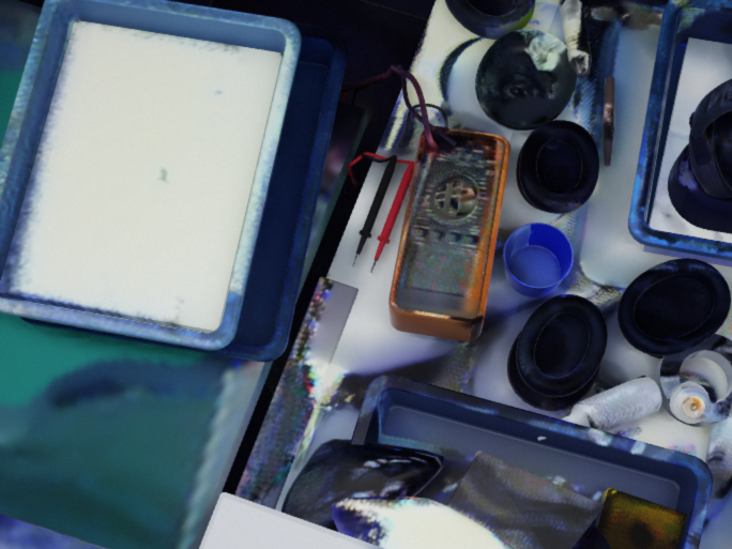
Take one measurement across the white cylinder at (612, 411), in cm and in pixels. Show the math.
Physical size ≈ 3.6 cm
Edge pixels: (604, 390), (619, 426)
Apparent size = √((619 − 604)² + (426 − 390)²) = 39 px
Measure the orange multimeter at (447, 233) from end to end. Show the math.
Physical size ≈ 20.7 cm
Edge pixels: (432, 335), (464, 130)
Apparent size = √((464 − 432)² + (335 − 130)²) = 207 px
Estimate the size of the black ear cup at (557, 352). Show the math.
Physical size ≈ 9.9 cm
Edge pixels: (538, 392), (585, 298)
Apparent size = √((585 − 538)² + (392 − 298)²) = 105 px
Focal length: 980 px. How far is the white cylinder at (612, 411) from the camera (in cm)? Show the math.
Distance = focal length × physical size / apparent size = 980 × 3.6 / 39 = 90.5 cm
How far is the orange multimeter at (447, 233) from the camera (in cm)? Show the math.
Distance = focal length × physical size / apparent size = 980 × 20.7 / 207 = 98.0 cm
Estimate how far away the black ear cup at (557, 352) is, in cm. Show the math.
Distance = focal length × physical size / apparent size = 980 × 9.9 / 105 = 92.4 cm
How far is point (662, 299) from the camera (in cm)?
93.2
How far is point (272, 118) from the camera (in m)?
0.919
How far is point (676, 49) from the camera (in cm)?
100.6
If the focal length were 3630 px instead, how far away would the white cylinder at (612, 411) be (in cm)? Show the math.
Distance = focal length × physical size / apparent size = 3630 × 3.6 / 39 = 335.1 cm
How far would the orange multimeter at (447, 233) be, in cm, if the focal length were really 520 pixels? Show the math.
Distance = focal length × physical size / apparent size = 520 × 20.7 / 207 = 52.0 cm
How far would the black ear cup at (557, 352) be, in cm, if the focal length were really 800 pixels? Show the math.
Distance = focal length × physical size / apparent size = 800 × 9.9 / 105 = 75.4 cm
